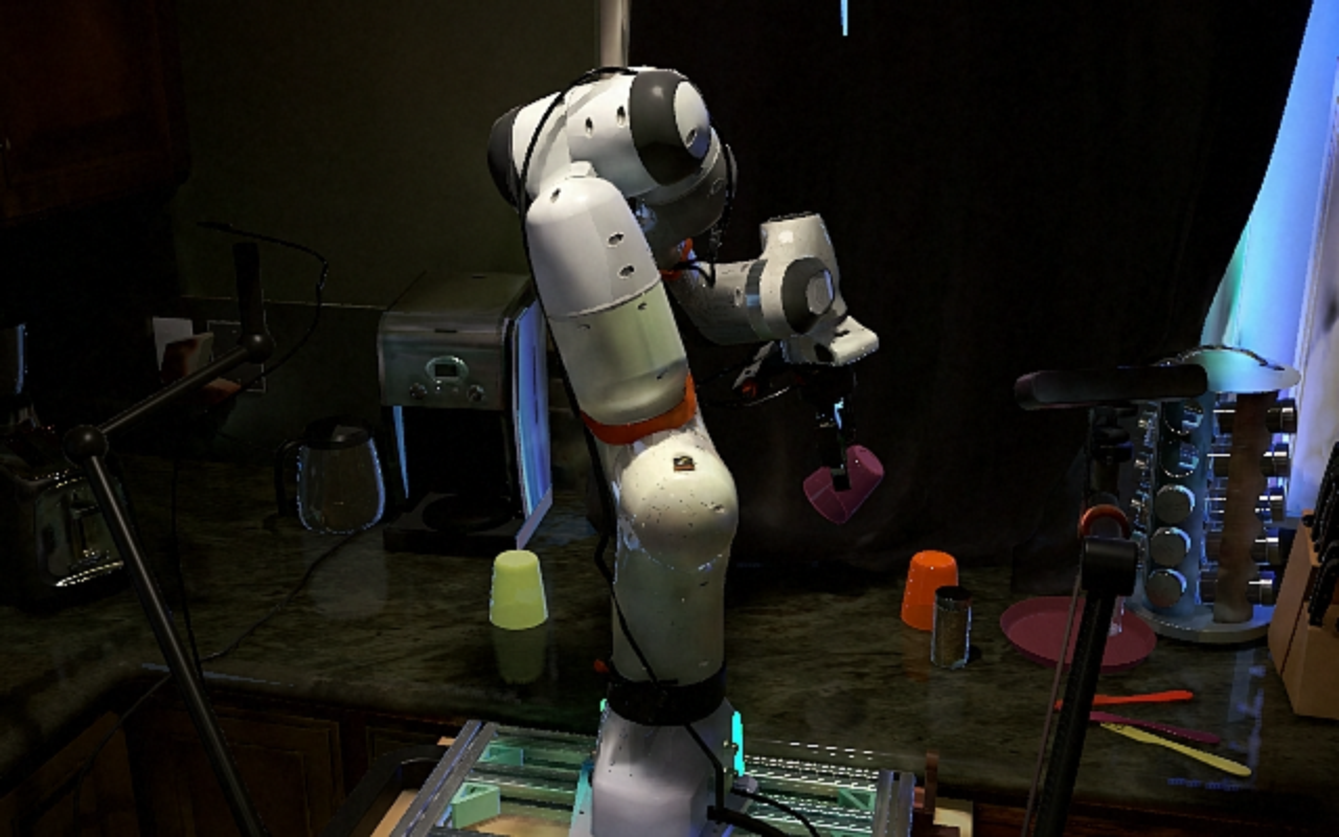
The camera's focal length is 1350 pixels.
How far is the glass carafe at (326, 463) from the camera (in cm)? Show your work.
Actual size: about 17.3 cm
Endpoints: (320, 418), (336, 533)
Size in pixels = sqrt((336 - 320)^2 + (533 - 418)^2) = 116 px
Depth = focal length * actual size / size in pixels = 1350 * 17.3 / 116 = 201.3 cm
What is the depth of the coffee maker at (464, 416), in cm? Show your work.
Actual size: about 42.1 cm
Endpoints: (460, 272), (468, 556)
Size in pixels = sqrt((468 - 460)^2 + (556 - 272)^2) = 284 px
Depth = focal length * actual size / size in pixels = 1350 * 42.1 / 284 = 200.1 cm
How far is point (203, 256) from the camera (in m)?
2.221
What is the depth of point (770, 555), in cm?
192.8
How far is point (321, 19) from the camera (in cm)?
204.7
